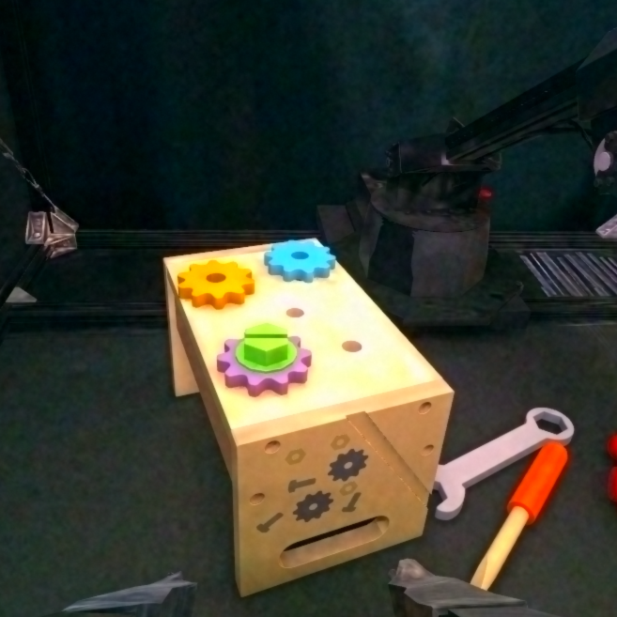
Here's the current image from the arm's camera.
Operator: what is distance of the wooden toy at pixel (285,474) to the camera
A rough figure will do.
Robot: About 32 centimetres
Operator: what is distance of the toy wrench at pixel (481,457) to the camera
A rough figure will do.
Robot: About 45 centimetres
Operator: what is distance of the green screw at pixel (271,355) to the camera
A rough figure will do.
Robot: About 33 centimetres
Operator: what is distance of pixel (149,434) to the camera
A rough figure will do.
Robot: About 48 centimetres
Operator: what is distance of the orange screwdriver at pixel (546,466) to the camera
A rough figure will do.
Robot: About 44 centimetres
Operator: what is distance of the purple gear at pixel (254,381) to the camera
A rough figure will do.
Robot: About 32 centimetres
